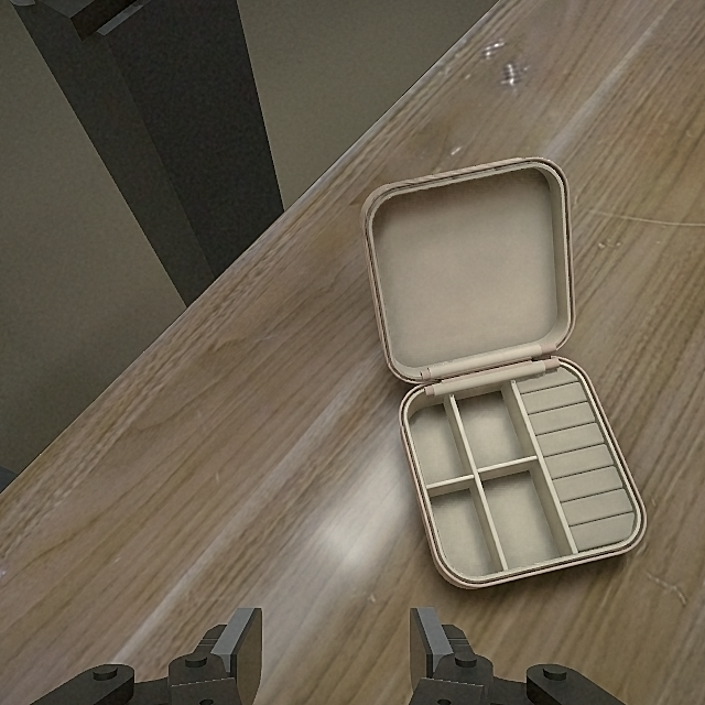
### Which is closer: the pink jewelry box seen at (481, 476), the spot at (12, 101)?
pink jewelry box seen at (481, 476)

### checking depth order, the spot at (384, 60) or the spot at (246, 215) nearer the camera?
spot at (246, 215)

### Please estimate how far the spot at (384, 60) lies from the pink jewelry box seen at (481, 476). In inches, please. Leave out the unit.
65.0

